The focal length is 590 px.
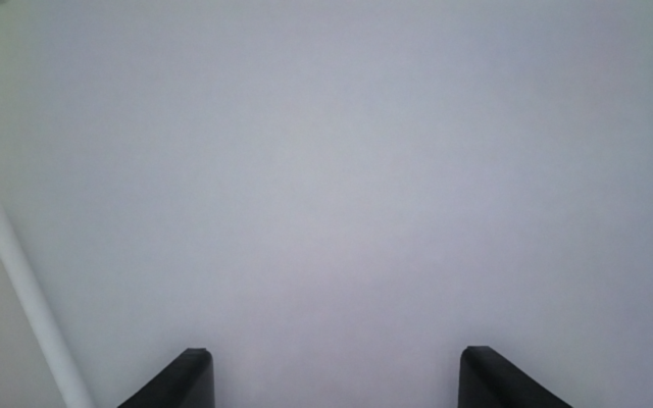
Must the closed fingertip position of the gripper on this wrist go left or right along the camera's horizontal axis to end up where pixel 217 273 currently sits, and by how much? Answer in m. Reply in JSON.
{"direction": "left", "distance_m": 0.029}

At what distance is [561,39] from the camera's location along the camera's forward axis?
0.589 feet

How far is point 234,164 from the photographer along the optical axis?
0.16 m

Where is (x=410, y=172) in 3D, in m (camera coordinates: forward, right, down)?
(0.160, 0.023, -0.008)

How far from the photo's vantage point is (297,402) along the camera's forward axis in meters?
0.13

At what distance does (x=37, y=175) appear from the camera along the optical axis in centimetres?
15.9

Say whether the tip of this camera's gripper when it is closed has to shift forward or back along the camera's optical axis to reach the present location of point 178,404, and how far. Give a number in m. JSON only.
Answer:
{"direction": "back", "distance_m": 0.027}

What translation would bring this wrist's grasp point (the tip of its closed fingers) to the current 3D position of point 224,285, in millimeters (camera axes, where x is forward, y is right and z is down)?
(25, -27, -18)

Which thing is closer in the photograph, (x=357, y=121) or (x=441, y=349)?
(x=441, y=349)

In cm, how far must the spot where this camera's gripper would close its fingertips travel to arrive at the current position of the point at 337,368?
1.6

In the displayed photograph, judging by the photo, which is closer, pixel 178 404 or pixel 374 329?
pixel 178 404

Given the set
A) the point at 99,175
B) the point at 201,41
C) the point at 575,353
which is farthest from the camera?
the point at 201,41

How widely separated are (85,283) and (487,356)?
0.10 metres

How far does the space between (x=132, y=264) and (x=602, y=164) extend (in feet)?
0.42

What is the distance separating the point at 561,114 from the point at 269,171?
0.09m

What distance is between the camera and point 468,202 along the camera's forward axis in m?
0.16

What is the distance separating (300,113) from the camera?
16.8 centimetres

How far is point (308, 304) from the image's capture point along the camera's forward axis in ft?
0.47

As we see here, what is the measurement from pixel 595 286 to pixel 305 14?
115mm

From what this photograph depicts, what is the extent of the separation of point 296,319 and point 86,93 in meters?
0.09

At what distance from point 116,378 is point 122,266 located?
28 mm

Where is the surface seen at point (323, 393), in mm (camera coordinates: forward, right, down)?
(135, -1, 43)

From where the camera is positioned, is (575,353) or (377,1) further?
(377,1)

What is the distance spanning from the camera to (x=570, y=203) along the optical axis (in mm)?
156

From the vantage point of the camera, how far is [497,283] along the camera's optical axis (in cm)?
14.6

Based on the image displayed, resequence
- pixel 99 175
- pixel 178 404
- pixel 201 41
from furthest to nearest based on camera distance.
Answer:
pixel 201 41 > pixel 99 175 > pixel 178 404

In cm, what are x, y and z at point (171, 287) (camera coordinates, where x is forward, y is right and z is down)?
(14.6, -3.8, 2.1)
